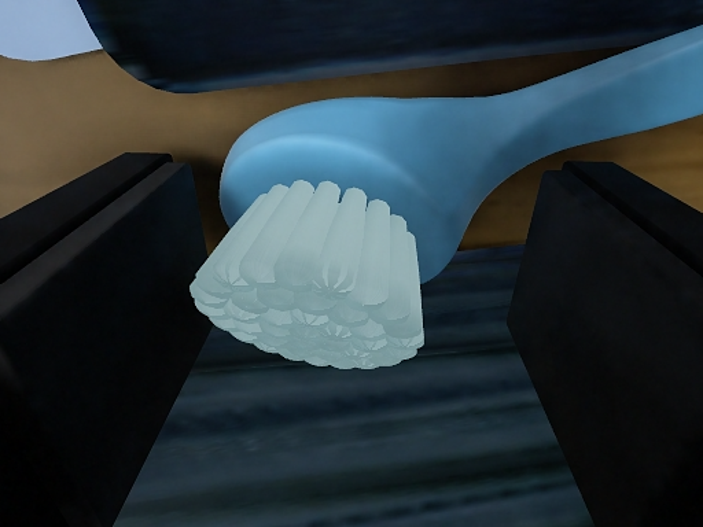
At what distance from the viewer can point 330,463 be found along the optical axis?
2.72 inches

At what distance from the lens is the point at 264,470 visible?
0.223 ft

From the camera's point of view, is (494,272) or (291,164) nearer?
(291,164)

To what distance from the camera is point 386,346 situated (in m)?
0.06

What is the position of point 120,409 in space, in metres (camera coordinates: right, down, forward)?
(-0.024, 0.015, 0.043)

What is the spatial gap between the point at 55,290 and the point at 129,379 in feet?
0.05

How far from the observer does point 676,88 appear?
6.2 cm

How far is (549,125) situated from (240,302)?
0.05 meters

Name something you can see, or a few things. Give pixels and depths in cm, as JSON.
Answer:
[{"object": "light blue brush", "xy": [291, 209], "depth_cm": 5.4}]

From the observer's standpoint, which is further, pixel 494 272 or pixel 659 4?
pixel 494 272

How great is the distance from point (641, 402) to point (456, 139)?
4.0cm

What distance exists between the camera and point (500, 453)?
0.07m

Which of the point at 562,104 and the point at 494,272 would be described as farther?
the point at 494,272

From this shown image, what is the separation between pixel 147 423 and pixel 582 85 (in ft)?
0.24

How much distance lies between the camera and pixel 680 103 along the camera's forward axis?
0.06 m

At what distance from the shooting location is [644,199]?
4.5 centimetres

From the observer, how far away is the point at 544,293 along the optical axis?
0.183ft

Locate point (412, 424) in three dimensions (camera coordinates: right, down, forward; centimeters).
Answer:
(1.1, 2.8, 7.3)
